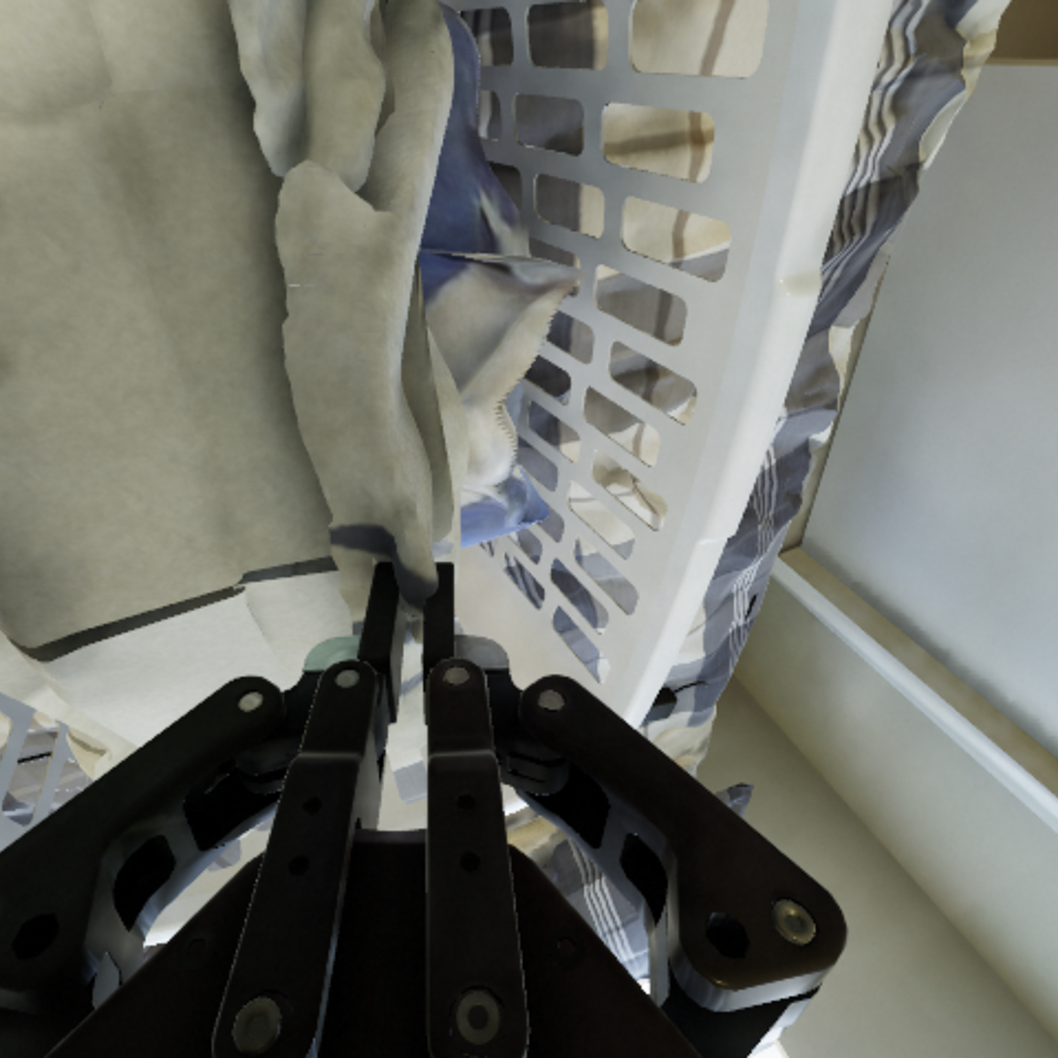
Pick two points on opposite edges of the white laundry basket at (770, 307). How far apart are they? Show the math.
Actual size ~ 29.7 cm
Edge pixels: (666, 73), (666, 676)
Size in the image = 676 - 73 = 603 px
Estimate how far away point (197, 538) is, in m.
0.16
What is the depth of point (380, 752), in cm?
12.8
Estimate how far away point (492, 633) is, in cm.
49.0
